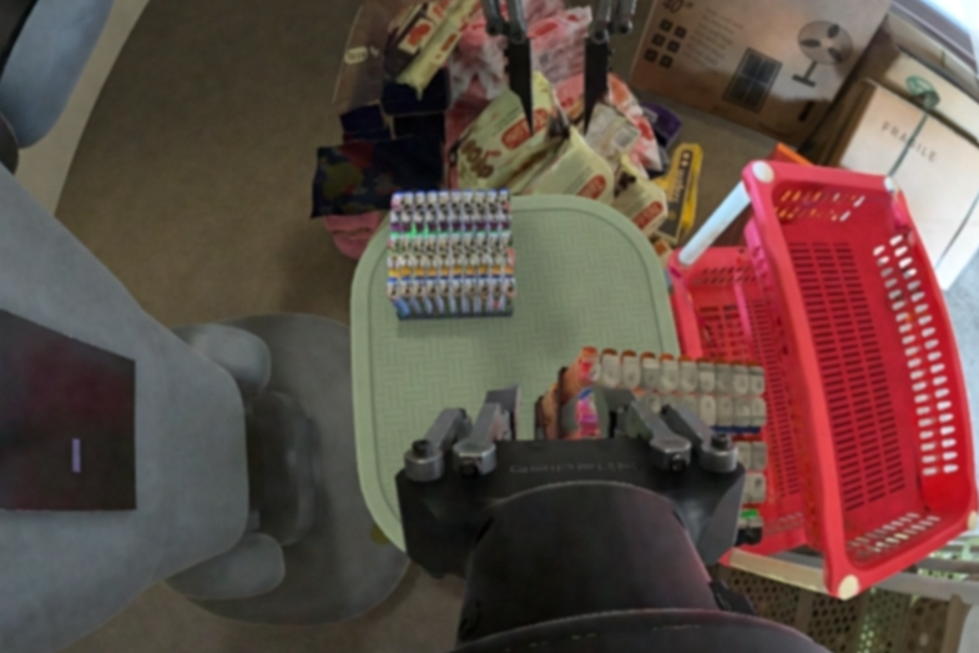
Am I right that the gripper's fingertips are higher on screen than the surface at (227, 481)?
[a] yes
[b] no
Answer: [a]
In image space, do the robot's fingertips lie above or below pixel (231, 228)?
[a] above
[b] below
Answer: [b]
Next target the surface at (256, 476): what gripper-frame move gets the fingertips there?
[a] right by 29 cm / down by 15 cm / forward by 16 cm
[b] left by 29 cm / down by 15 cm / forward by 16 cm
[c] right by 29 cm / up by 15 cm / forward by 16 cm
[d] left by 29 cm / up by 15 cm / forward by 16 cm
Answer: [b]
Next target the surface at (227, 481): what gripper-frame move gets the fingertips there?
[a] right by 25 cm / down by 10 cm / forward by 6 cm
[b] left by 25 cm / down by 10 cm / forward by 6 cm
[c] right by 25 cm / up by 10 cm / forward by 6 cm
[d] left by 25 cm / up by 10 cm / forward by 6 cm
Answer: [b]
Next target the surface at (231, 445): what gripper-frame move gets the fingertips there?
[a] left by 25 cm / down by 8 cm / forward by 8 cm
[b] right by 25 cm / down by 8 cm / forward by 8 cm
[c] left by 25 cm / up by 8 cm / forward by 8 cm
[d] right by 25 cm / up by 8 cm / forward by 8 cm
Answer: [a]
